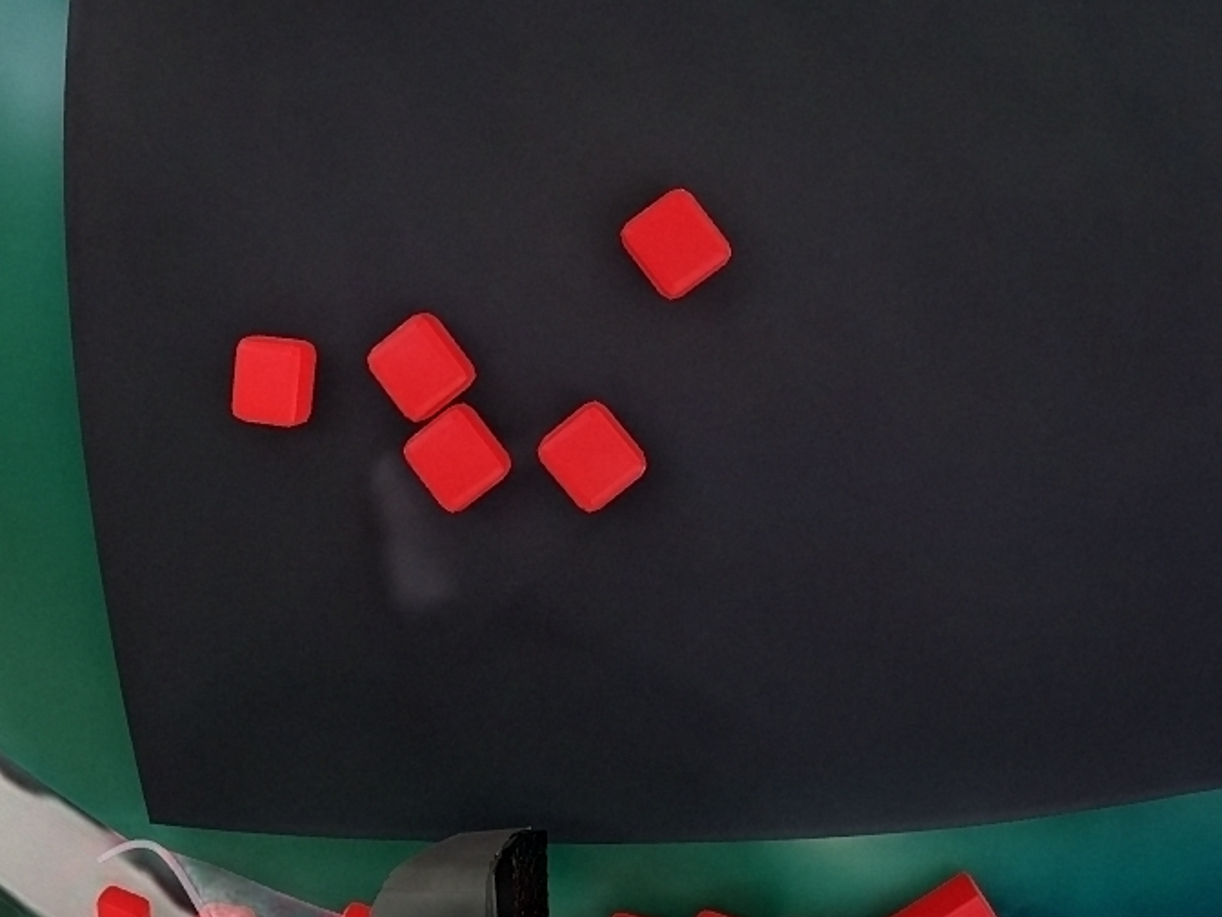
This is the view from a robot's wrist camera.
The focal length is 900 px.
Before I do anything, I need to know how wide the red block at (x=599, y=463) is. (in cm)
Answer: I'd put it at 1.2 cm.
